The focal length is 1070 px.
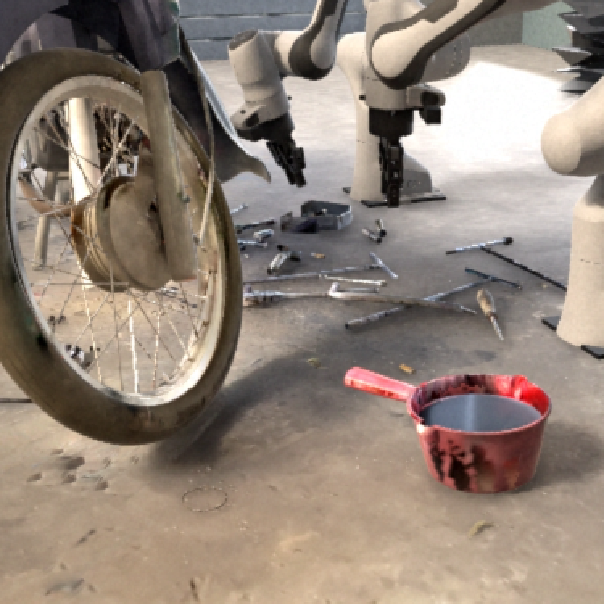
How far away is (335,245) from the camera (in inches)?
87.84

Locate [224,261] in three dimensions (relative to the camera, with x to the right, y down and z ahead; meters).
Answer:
(-0.113, -0.061, 1.601)

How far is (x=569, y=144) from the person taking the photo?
1543mm

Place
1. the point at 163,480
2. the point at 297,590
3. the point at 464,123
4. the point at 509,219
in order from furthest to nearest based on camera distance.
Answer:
1. the point at 464,123
2. the point at 509,219
3. the point at 163,480
4. the point at 297,590

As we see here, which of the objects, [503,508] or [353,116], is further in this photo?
[353,116]

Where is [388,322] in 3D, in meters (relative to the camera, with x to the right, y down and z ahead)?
(0.149, 0.035, 1.821)

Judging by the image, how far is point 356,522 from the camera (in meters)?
1.249

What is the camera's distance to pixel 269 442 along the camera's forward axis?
4.718 feet

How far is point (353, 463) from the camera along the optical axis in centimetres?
137.8

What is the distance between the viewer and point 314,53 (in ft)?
7.034

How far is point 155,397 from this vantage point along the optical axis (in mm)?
1400

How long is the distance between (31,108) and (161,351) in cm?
54.3

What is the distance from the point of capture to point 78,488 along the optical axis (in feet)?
4.409

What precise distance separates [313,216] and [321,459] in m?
1.025

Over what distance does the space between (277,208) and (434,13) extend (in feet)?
3.447

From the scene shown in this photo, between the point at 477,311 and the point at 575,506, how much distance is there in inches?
25.19

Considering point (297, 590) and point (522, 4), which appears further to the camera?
point (522, 4)
